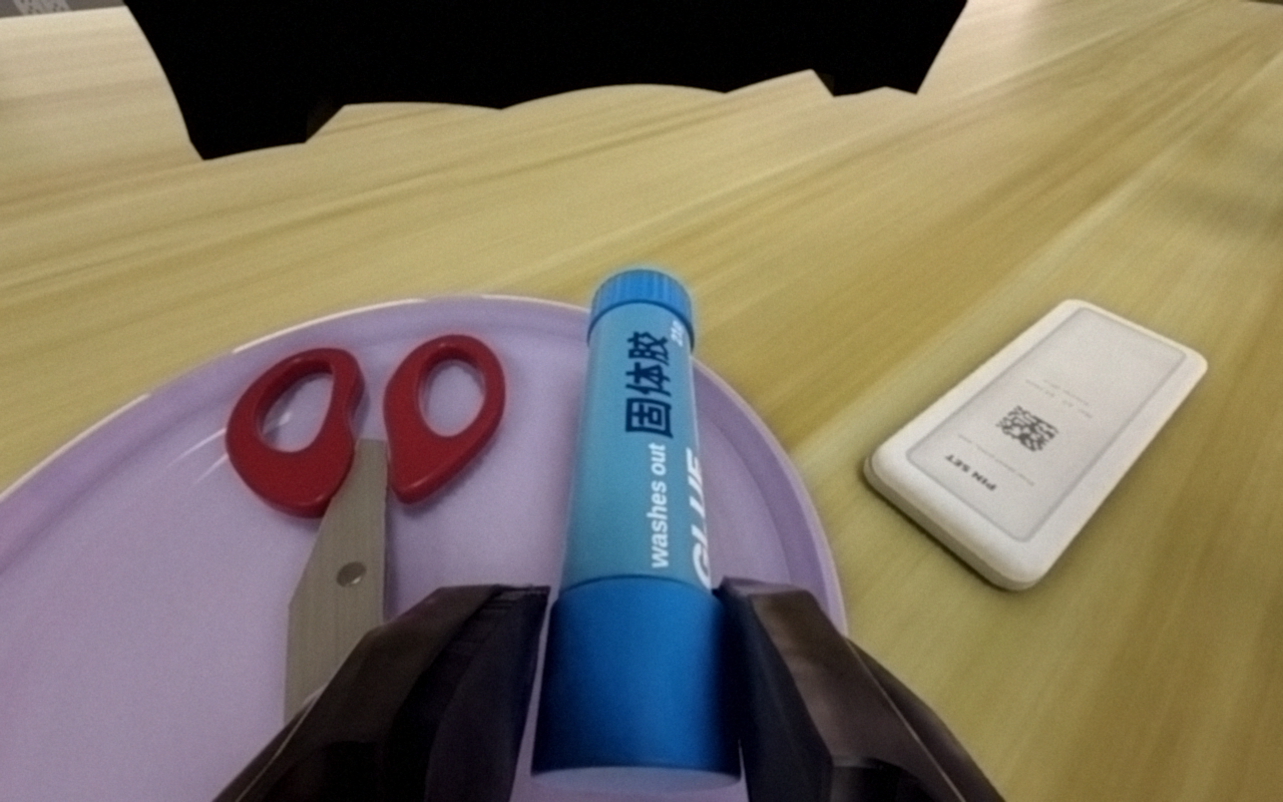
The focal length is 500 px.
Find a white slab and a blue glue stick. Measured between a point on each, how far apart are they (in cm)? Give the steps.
White slab: pixel (1075, 439), depth ≈ 14.5 cm
Blue glue stick: pixel (658, 707), depth ≈ 5.7 cm
Difference across the image ≈ 12.7 cm
Depth difference = 14.5 − 5.7 = 8.8 cm
Total distance = √(difference across the image² + depth difference²) = √(12.7² + 8.8²) = 15.5 cm
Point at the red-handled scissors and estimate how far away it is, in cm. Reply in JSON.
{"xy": [346, 479], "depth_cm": 12.5}
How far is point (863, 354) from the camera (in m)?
0.19
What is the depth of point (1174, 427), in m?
0.17
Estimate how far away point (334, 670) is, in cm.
9.5
